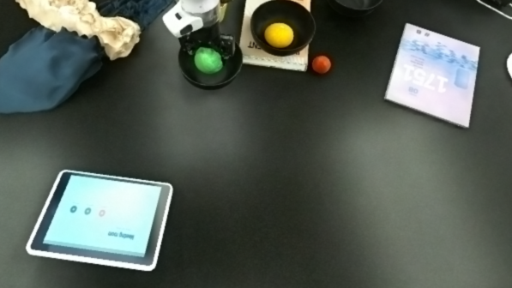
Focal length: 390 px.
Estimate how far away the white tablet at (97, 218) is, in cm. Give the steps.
Actual span: about 26.5 cm
Opposite edges: (42, 211), (164, 228)
Span in the image = sqrt((164 - 42)^2 + (228 - 211)^2) = 123 px
Distance from the camera = focal length * actual span / span in the image = 390 * 26.5 / 123 = 84.0 cm
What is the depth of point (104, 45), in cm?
103.0
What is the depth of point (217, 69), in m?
1.03
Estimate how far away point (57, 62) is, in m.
1.01
